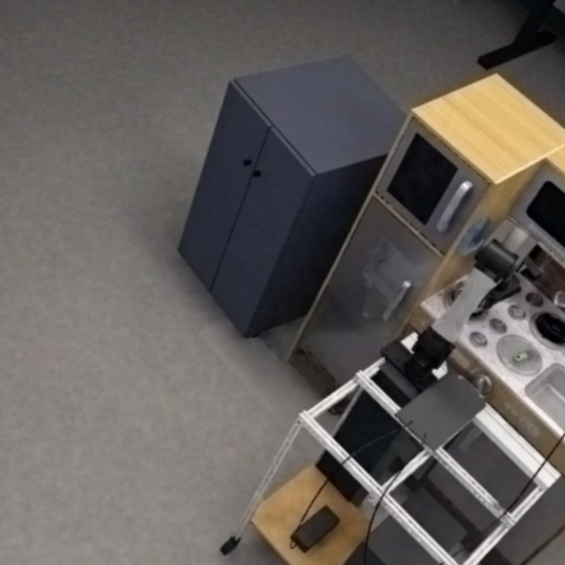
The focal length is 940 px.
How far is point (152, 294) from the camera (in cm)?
312.9
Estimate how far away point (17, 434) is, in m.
2.659
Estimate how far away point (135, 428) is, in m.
2.785
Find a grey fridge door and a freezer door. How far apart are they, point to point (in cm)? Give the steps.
Grey fridge door: at (374, 262), depth ≈ 269.2 cm
Freezer door: at (440, 196), depth ≈ 238.6 cm
Offset in the image plane ≈ 20.2 cm
Depth offset = 269.2 − 238.6 = 30.6 cm
Straight-line distance = √(offset in the image plane² + depth offset²) = √(20.2² + 30.6²) = 36.7 cm
